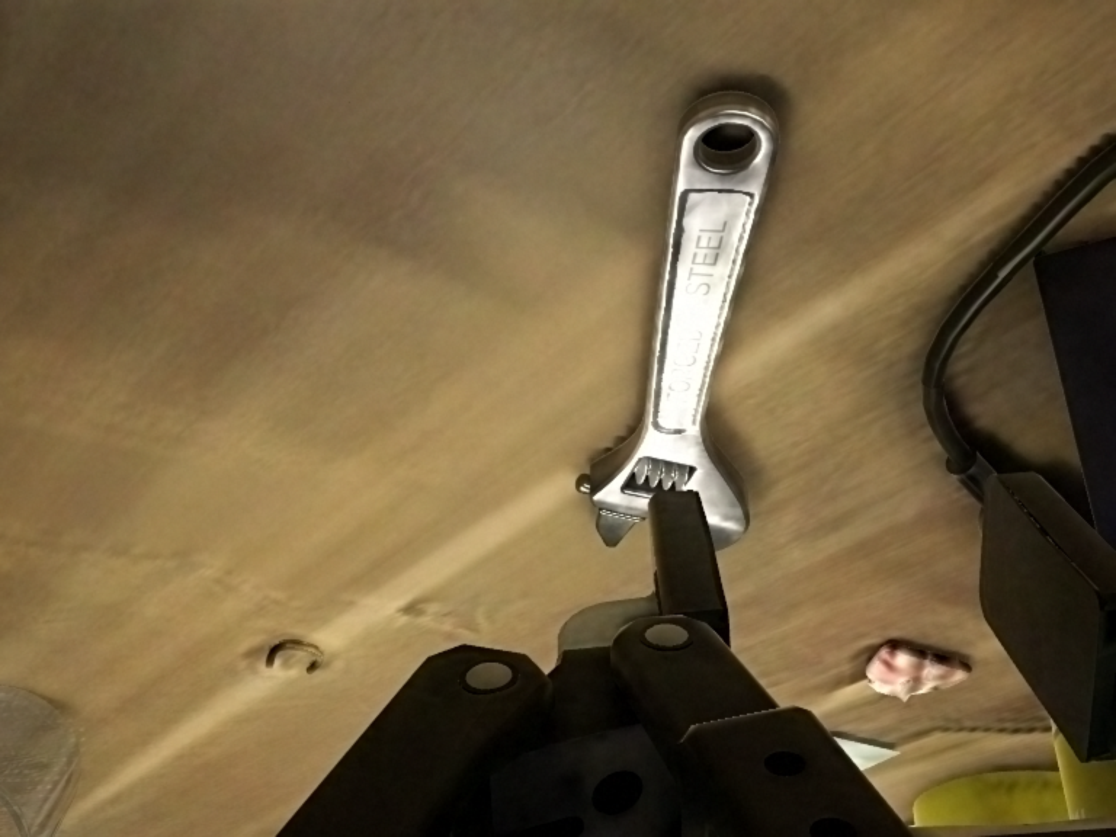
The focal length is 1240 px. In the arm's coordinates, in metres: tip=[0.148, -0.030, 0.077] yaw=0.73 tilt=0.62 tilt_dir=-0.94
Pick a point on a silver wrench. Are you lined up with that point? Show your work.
Silver wrench: at (695, 266)
Spot straight below the gripper: (797, 151)
Offset right in the picture ~ -0.018 m
Offset up in the picture ~ -0.023 m
Picture right, in the arm's axes = (cos(yaw), sin(yaw)) = (cos(0.73), sin(0.73)) = (0.745, 0.667)
Picture up, in the arm's axes = (-sin(yaw), cos(yaw)) = (-0.667, 0.745)
Move = offset right * picture right + offset up * picture up = -0.018 * (0.745, 0.667) + (-0.023) * (-0.667, 0.745) = (0.002, -0.029) m
New position = tip + move = (0.148, -0.030) + (0.002, -0.029) = (0.150, -0.059) m
Length of the move = sqrt(0.002**2 + (-0.029)**2) = 0.029 m
Lined up (within 0.02 m)? 0.029 >= 0.02, so no
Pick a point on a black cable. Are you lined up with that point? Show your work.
Black cable: at (1078, 189)
Spot straight below the gripper: (797, 151)
Offset right in the picture ~ 0.048 m
Offset up in the picture ~ -0.005 m
Picture right, in the arm's axes = (cos(yaw), sin(yaw)) = (cos(0.73), sin(0.73)) = (0.745, 0.667)
Picture up, in the arm's axes = (-sin(yaw), cos(yaw)) = (-0.667, 0.745)
Move = offset right * picture right + offset up * picture up = 0.048 * (0.745, 0.667) + (-0.005) * (-0.667, 0.745) = (0.039, 0.028) m
New position = tip + move = (0.148, -0.030) + (0.039, 0.028) = (0.187, -0.002) m
Length of the move = sqrt(0.039**2 + 0.028**2) = 0.048 m
Lined up (within 0.02 m)? 0.048 >= 0.02, so no
